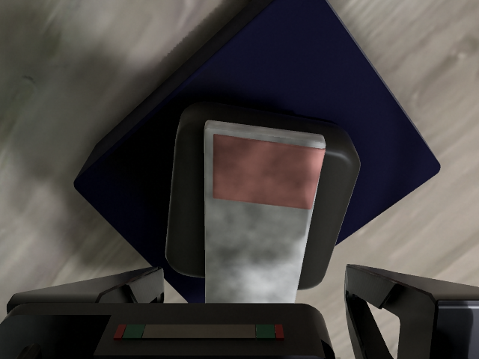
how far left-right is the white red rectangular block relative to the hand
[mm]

3 millimetres to the left

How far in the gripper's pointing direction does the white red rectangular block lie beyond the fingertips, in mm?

approx. 39 millimetres

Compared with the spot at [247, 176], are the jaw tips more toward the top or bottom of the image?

bottom

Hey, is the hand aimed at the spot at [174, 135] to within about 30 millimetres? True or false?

false

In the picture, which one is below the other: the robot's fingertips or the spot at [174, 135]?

the robot's fingertips

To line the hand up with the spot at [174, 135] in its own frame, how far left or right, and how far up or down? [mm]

38 millimetres to the left, 43 millimetres up

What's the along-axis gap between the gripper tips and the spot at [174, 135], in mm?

approx. 74 millimetres

